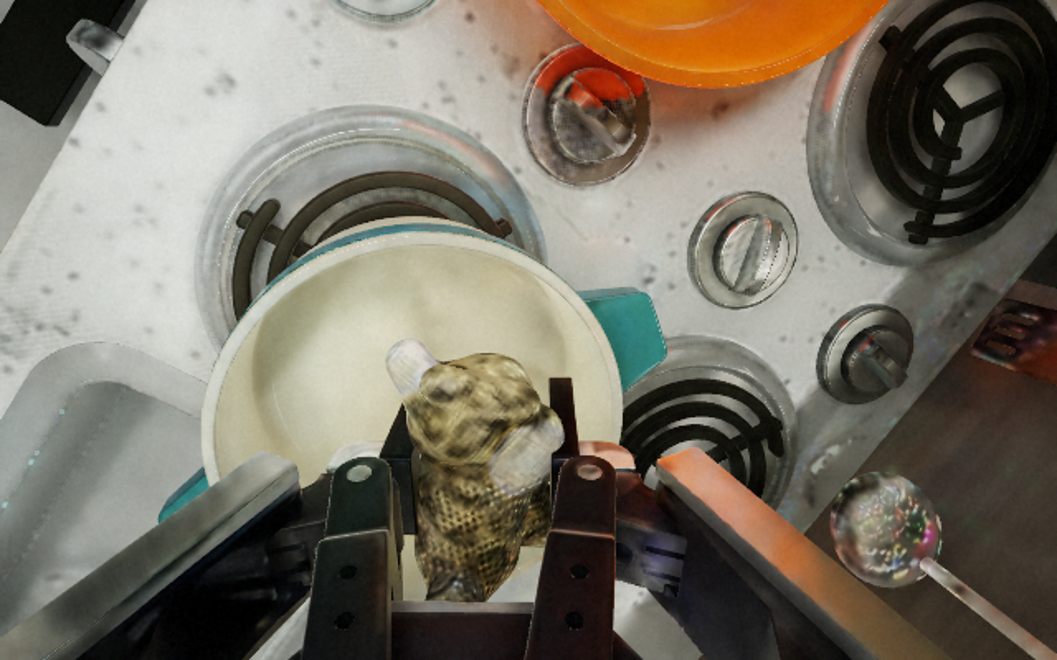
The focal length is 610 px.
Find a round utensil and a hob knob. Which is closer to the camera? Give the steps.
Round utensil: at (887, 538), depth ≈ 25.9 cm
Hob knob: at (583, 113), depth ≈ 22.3 cm
Comparison: 22.3 < 25.9
Closer to the camera: hob knob
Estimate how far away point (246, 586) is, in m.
0.108
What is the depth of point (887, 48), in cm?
25.4
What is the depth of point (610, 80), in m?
0.229
